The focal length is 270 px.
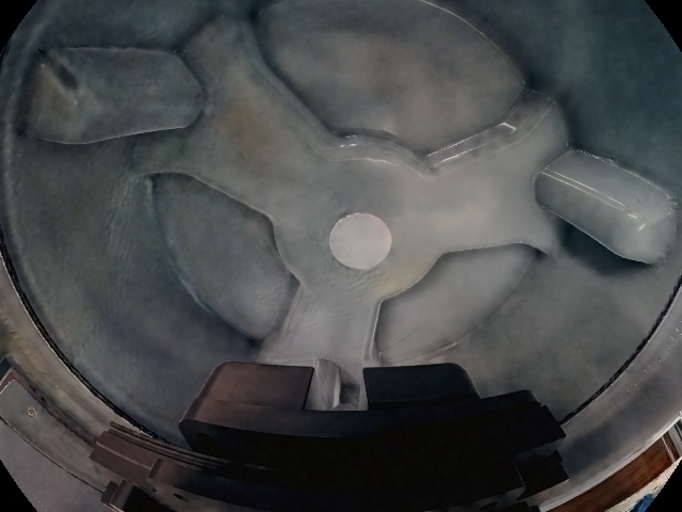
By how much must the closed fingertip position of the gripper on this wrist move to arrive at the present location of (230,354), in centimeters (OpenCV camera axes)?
(-7.1, -2.6, 1.4)

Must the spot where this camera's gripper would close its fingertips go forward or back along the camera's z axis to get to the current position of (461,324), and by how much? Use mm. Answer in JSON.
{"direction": "forward", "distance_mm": 24}

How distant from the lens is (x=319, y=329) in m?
0.143

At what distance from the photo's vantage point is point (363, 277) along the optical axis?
12.5 centimetres

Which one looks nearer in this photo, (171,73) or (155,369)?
(171,73)

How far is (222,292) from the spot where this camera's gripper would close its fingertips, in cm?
9.9

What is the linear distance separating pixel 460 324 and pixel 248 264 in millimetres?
137

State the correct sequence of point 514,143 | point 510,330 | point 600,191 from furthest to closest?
point 510,330 → point 514,143 → point 600,191

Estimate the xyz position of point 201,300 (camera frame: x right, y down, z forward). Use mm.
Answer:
(-87, 28, 154)

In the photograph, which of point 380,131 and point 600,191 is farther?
point 380,131

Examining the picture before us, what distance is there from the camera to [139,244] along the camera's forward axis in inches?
4.48

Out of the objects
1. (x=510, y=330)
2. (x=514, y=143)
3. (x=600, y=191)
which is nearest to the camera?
(x=600, y=191)

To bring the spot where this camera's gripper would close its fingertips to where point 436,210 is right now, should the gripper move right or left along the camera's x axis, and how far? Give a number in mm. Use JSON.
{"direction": "right", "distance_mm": 38}

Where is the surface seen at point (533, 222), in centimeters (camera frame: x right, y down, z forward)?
(9.3, -1.6, 10.9)

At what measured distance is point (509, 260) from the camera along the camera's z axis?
0.454 feet

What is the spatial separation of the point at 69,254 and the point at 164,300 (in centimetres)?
6.6

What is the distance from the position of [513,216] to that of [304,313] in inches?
4.43

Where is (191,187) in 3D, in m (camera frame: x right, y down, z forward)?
(-0.074, -0.034, 0.119)

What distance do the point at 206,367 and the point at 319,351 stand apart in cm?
6.8

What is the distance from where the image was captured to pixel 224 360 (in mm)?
149

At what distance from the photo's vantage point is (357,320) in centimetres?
13.9

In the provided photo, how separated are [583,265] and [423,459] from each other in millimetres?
132

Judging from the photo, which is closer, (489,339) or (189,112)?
(189,112)

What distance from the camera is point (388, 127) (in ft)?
0.345

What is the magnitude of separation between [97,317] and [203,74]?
0.110m

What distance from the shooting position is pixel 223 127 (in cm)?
9.1

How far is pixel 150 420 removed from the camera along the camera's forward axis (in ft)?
0.298
